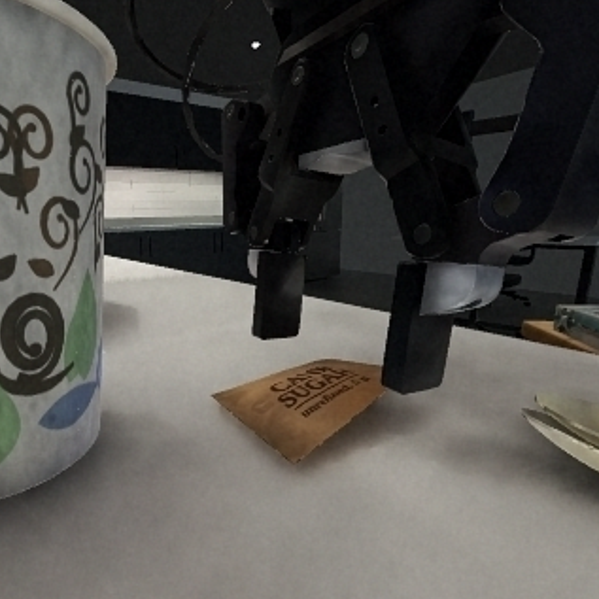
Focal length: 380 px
Out of point (443,458) and point (509,550), which one is the farther away?
[A] point (509,550)
[B] point (443,458)
[B] point (443,458)
camera to the brown sugar packet at (303,392) distance pls
[A] 0.084 m
[B] 0.136 m
[B] 0.136 m
camera to point (301,225) distance pls
[A] 0.172 m
[B] 0.282 m
[A] 0.172 m
How distant is the brown sugar packet at (303,392) from point (443,458)?
[A] 0.027 m
[B] 0.045 m
[B] 0.045 m
Is point (543,558) nearer to the point the photo was taken from than point (201,450)?
[A] Yes
[B] No
[A] Yes
the depth at point (558,352)?
[A] 0.754 m
[B] 1.396 m
[C] 0.408 m
[D] 0.220 m
[D] 0.220 m
Point (301,225) and point (526,505): distance?
[A] 0.030 m
[B] 0.015 m
[C] 0.120 m
[D] 0.060 m
[C] 0.120 m
How far does point (526,505) lie from the point of view of this shot?
[A] 0.104 m
[B] 0.211 m
[A] 0.104 m
